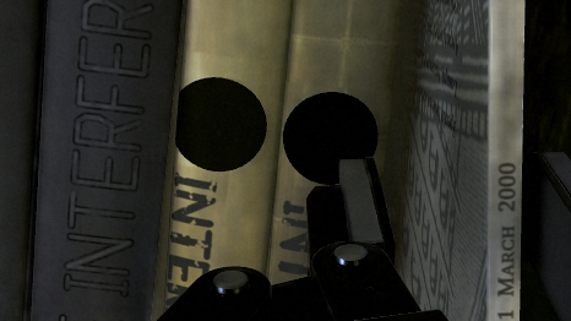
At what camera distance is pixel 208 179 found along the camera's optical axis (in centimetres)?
22.0

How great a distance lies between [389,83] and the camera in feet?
0.707

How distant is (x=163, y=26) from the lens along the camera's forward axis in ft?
0.689

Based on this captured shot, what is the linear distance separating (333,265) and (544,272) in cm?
5.3

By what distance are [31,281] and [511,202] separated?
0.150 meters

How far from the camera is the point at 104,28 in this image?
20.9 cm

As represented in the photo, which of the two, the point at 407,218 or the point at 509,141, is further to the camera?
the point at 407,218

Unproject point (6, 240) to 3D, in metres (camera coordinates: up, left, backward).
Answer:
(-0.022, 0.077, -0.225)

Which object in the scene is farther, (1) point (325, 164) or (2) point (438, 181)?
(1) point (325, 164)

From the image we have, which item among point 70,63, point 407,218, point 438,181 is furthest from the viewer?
point 407,218

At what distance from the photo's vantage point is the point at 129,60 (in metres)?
0.211

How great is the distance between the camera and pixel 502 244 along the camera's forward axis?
0.153 metres

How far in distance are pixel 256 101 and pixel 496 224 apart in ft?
0.269

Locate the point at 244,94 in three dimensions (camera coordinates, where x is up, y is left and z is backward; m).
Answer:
(0.017, 0.011, -0.213)

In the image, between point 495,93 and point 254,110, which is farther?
point 254,110

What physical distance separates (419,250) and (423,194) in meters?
0.015

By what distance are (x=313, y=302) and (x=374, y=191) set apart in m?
0.031

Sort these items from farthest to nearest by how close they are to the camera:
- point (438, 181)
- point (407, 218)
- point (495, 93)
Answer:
point (407, 218), point (438, 181), point (495, 93)

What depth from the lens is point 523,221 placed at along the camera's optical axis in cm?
16.7

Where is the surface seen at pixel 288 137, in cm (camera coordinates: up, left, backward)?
(0.6, -0.1, -21.6)

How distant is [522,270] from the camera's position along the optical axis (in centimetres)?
23.3

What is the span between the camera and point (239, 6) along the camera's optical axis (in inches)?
8.14
